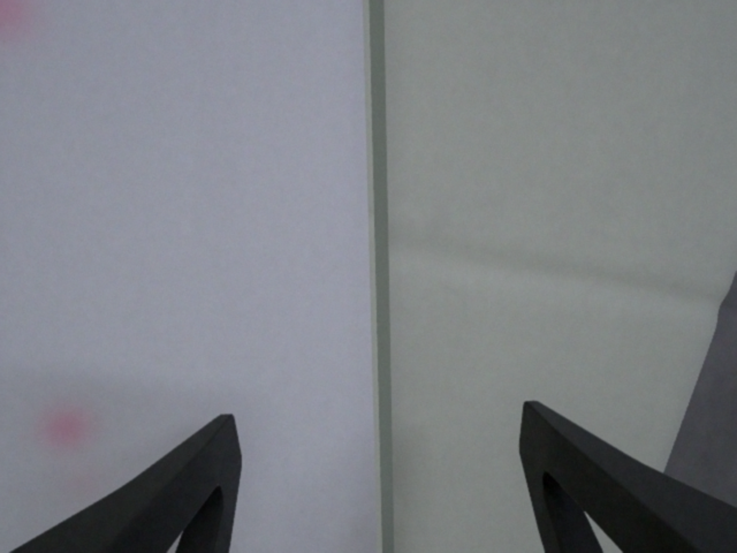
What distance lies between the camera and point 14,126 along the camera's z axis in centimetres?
11.6

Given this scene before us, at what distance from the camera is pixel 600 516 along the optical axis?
7.6 cm

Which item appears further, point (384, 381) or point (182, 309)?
point (182, 309)

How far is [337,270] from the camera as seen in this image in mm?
145

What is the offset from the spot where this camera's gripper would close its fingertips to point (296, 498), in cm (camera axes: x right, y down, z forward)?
(-2.4, 3.3, 4.2)

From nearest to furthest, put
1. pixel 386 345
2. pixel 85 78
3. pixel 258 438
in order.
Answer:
1. pixel 386 345
2. pixel 85 78
3. pixel 258 438

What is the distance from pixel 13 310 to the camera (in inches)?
4.82

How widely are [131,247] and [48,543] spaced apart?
8.0cm

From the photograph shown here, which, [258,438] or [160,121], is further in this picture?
[258,438]

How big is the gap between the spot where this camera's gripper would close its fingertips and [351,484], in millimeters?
57

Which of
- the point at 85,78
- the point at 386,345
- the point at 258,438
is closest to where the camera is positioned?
the point at 386,345

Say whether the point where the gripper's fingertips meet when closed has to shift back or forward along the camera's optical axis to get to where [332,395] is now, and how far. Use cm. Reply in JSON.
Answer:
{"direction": "forward", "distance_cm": 3.9}

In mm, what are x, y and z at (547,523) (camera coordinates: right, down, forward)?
(34, 47, 97)

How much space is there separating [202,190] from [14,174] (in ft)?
0.135

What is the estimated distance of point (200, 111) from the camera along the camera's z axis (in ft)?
0.415

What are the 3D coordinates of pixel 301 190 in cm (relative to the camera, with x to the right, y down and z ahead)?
(-1.8, -2.3, 13.7)

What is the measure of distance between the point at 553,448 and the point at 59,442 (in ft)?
0.395

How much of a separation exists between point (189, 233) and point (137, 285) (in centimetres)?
1.8

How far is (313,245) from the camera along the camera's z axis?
141 mm

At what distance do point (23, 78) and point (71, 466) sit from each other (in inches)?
3.78

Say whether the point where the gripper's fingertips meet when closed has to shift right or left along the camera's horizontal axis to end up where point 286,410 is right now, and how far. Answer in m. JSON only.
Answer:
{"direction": "left", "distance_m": 0.026}

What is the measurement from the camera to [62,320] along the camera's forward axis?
126mm

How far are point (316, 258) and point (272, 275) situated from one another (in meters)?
0.013

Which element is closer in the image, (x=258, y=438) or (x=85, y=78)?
(x=85, y=78)

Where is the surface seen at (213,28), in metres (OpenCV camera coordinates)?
(-0.038, -0.061, 0.124)

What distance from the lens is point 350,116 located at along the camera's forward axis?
13.8 cm

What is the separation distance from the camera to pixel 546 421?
0.095m
